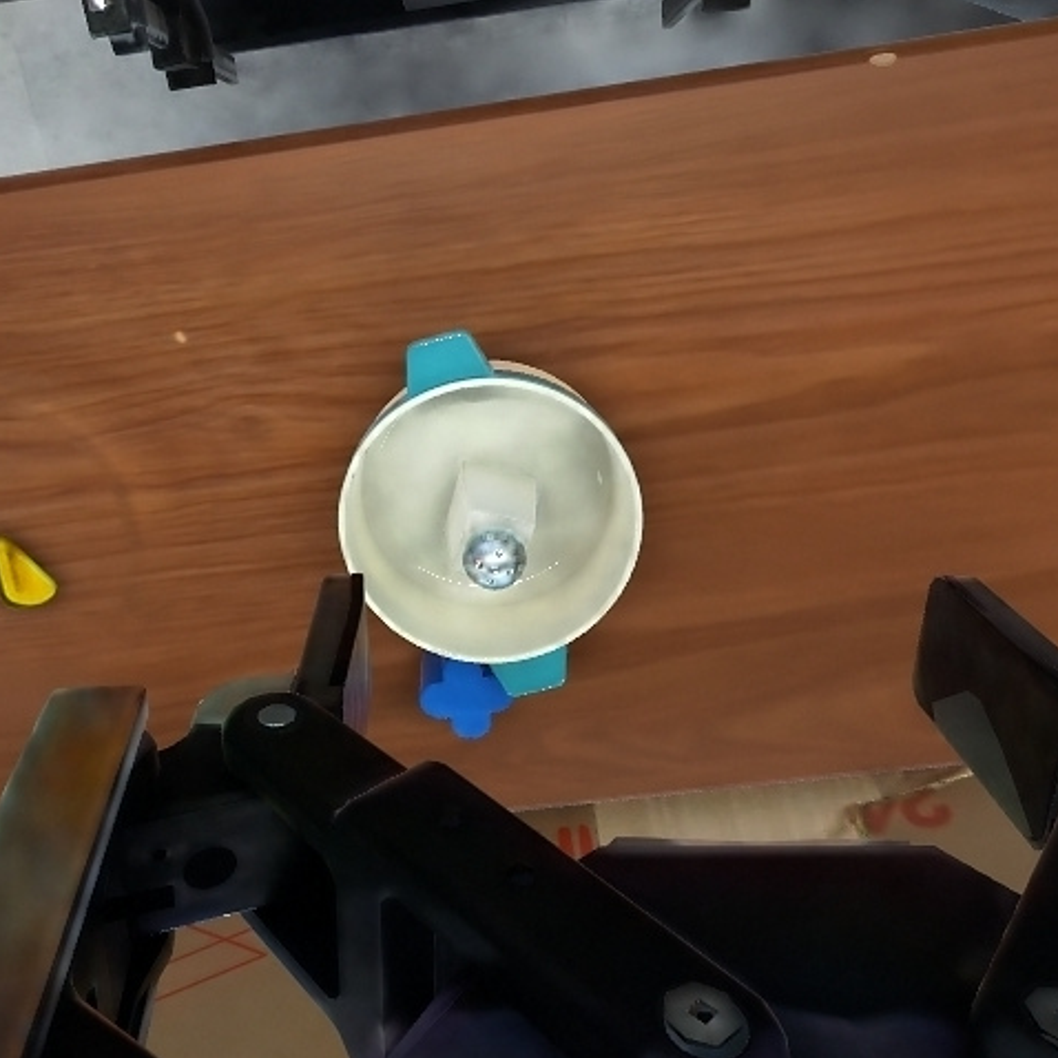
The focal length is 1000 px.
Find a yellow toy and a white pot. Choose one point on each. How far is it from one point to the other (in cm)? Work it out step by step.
Yellow toy: at (5, 563), depth ~ 47.7 cm
White pot: at (452, 616), depth ~ 45.9 cm
Gap across the image ~ 21.3 cm
Depth gap = 47.7 - 45.9 = 1.8 cm
Total distance = sqrt(gap across the image**2 + depth gap**2) = sqrt(21.3**2 + 1.8**2) = 21.4 cm
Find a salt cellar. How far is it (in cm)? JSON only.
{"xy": [481, 538], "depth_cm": 39.7}
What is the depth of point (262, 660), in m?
0.499
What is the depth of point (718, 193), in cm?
43.1
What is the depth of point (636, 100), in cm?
42.1
